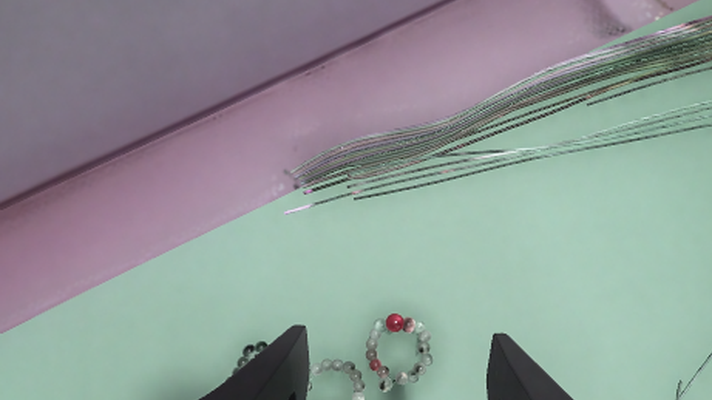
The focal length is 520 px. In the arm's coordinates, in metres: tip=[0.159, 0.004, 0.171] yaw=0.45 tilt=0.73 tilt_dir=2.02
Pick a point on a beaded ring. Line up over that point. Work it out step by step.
Beaded ring: pixel (385, 325)
Going straight down, the gripper lands at: (399, 345)
Error right in the image ≈ -0.006 m
Error up in the image ≈ 0.008 m
Image right, in the arm's axes = (cos(yaw), sin(yaw)) = (cos(0.45), sin(0.45)) = (0.900, 0.435)
Image up, in the arm's axes = (-sin(yaw), cos(yaw)) = (-0.435, 0.900)
Move = error right × image right + error up × image up = -0.006 × (0.900, 0.435) + 0.008 × (-0.435, 0.900) = (-0.009, 0.005) m
Goal = tip + move = (0.159, 0.004) + (-0.009, 0.005) = (0.150, 0.009) m
Length of the move = √((-0.009)² + 0.005²) = 0.010 m
Lined up before moving (within 0.02 m)? 0.010 < 0.02, so yes
